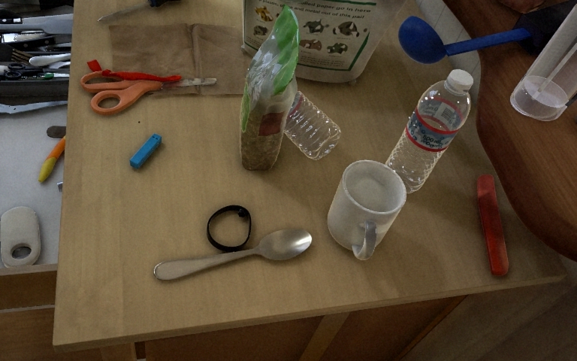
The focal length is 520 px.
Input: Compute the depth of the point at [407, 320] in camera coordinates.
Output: 1032 mm
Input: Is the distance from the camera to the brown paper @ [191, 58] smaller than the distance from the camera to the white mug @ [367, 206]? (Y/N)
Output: N
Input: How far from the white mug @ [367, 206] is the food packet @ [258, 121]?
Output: 185 mm
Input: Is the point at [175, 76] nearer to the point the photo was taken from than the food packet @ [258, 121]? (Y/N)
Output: N
